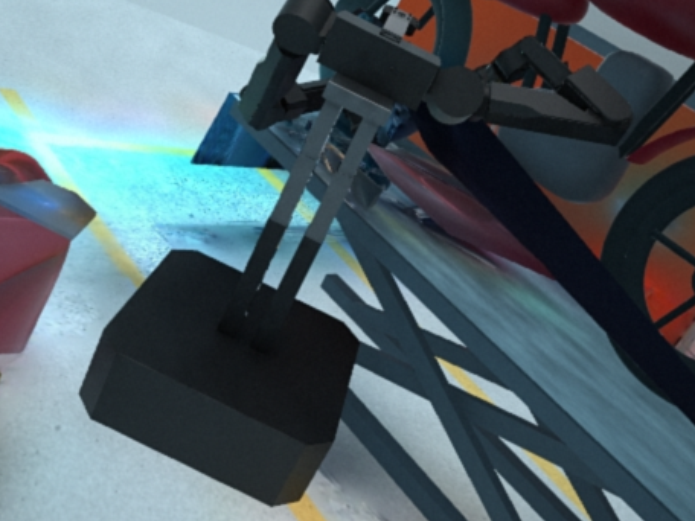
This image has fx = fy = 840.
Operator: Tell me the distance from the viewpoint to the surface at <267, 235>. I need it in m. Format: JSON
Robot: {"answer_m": 2.03}
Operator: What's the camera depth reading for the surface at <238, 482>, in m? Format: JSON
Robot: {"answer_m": 2.01}
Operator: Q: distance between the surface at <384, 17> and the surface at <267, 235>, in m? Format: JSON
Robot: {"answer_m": 0.60}
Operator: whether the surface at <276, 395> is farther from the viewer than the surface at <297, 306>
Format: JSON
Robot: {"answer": false}
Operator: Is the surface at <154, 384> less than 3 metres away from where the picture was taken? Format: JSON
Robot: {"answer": true}
